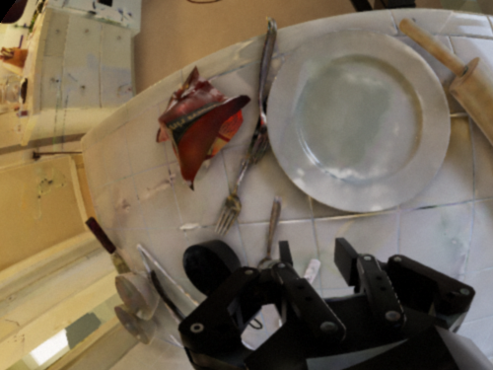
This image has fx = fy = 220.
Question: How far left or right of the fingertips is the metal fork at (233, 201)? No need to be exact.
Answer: 8cm to the left

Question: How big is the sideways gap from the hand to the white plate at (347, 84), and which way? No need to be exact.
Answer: 6cm to the right

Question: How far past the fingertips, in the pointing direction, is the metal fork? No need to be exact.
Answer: 15cm

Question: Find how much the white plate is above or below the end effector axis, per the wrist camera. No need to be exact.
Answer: 16cm up

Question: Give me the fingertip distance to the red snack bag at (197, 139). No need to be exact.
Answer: 17cm

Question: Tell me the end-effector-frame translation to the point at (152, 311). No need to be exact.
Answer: 29cm to the left, then 25cm down, then 20cm forward

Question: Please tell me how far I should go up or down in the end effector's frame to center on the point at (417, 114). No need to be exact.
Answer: 12cm up

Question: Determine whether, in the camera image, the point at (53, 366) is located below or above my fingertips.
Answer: below

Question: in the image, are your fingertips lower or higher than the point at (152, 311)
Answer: higher

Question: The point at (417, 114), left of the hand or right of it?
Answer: right

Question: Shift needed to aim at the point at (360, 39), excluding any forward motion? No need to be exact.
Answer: 7cm to the right, then 21cm up

